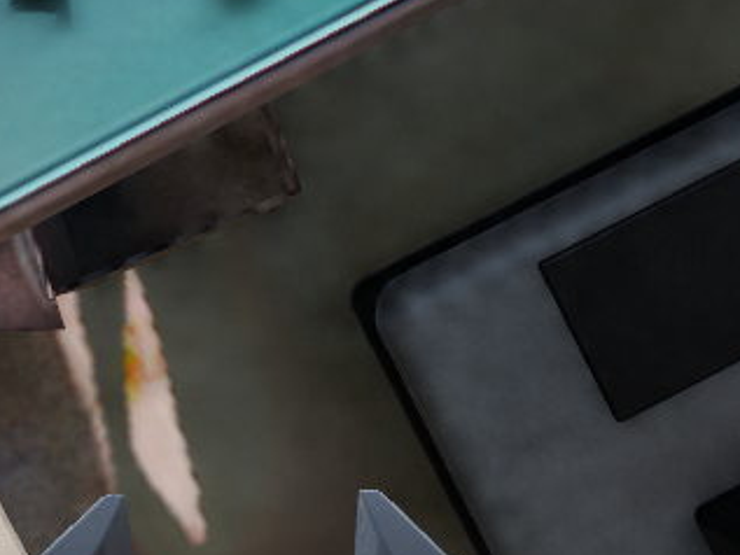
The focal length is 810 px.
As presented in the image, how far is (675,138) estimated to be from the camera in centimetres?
73.7

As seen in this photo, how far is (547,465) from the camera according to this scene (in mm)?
697

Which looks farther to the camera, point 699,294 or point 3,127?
point 699,294

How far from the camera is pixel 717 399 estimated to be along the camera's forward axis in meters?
0.72

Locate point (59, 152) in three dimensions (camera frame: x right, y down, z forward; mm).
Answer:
(-62, -25, 154)

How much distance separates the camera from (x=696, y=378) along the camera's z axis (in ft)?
2.31

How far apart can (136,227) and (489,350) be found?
36.7cm

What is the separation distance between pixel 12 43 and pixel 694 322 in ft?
2.14

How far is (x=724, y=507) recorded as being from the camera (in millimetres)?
692

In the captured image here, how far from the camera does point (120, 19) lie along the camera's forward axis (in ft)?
0.51

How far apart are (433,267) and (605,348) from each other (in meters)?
0.15

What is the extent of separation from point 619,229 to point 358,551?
24.43 inches

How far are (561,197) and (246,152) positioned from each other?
312 mm

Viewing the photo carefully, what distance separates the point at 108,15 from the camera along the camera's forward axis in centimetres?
15.5

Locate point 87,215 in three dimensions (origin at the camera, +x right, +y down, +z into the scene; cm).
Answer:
(-28.3, -6.2, 78.5)

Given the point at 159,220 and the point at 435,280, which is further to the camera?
the point at 159,220

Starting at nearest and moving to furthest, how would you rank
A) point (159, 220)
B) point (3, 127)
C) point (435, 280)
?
point (3, 127)
point (435, 280)
point (159, 220)

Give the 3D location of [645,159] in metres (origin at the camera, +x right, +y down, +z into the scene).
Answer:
(0.235, -0.102, 0.725)

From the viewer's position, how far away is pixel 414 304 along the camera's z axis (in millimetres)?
684

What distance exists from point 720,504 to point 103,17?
2.231ft

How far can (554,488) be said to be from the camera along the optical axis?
69.8cm

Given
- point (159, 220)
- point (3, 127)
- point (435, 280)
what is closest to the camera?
point (3, 127)
